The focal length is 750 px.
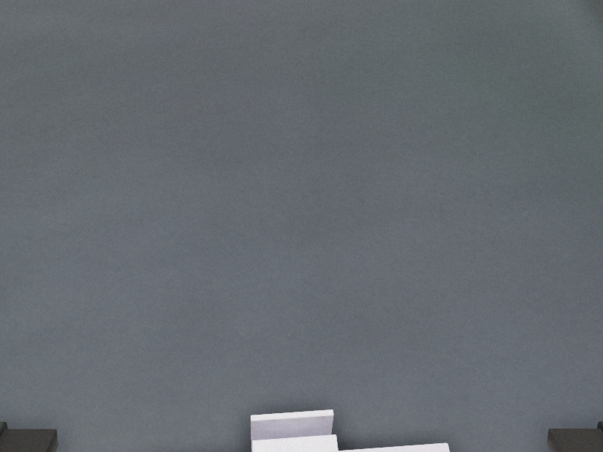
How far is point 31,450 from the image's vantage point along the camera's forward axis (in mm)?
101

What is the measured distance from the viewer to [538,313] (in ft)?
0.504

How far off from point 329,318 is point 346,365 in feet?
0.040

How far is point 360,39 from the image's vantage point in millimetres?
235

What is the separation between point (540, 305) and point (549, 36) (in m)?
0.115

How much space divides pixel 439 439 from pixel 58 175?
11.0 cm

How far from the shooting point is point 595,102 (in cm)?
21.2

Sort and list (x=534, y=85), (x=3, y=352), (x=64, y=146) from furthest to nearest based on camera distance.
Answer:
(x=534, y=85)
(x=64, y=146)
(x=3, y=352)

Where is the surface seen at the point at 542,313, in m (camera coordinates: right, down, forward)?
(0.049, 0.018, 0.154)

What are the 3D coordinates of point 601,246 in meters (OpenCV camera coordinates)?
(0.066, 0.005, 0.169)

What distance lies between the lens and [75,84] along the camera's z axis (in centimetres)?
21.3

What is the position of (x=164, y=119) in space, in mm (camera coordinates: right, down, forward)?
(-37, -28, 201)

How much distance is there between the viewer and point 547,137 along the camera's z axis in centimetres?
19.9

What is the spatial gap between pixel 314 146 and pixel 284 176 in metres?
0.015

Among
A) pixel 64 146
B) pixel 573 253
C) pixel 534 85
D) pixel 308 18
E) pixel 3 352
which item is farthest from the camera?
pixel 308 18

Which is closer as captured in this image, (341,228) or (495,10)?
(341,228)

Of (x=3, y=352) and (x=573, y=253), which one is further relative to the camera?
(x=573, y=253)

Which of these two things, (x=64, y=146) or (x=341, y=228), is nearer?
(x=341, y=228)

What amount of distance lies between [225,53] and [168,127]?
4.0 centimetres

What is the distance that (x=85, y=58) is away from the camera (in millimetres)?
224

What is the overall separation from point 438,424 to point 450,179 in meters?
0.071

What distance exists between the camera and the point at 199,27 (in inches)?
9.42

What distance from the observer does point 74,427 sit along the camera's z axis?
130 mm
